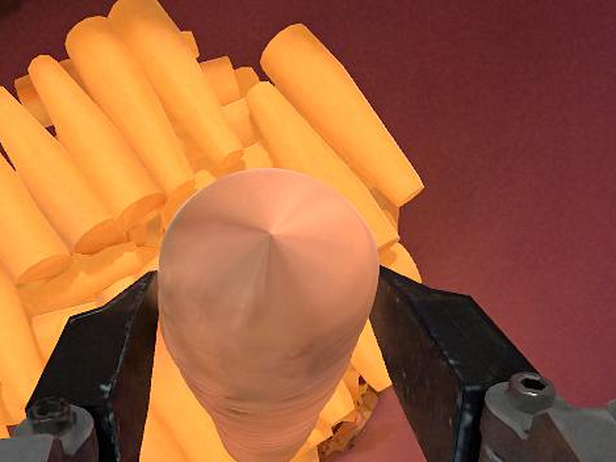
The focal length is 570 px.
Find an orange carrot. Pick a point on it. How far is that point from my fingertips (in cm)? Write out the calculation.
Where the fingertips would meet: at (258, 274), depth ≈ 13.7 cm
Orange carrot: at (239, 298), depth ≈ 10.4 cm
Ahead = object depth - fingertip depth = 10.4 - 13.7 = -3.3 cm
Right of the fingertips ≈ -0.5 cm
Down from the fingertips ≈ 0.4 cm
Total distance = √(ahead² + right² + down²) = √((-3.3)² + (-0.5)² + 0.4²) = 3.4 cm
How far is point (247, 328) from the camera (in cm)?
10.3
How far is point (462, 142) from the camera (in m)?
0.350
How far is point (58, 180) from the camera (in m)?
0.358
